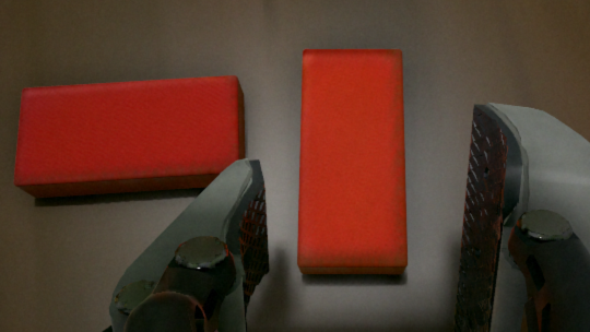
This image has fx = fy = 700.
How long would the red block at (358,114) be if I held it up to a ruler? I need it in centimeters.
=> 6 centimeters
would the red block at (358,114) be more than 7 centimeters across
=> no
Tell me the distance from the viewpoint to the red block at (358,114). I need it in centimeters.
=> 19 centimeters
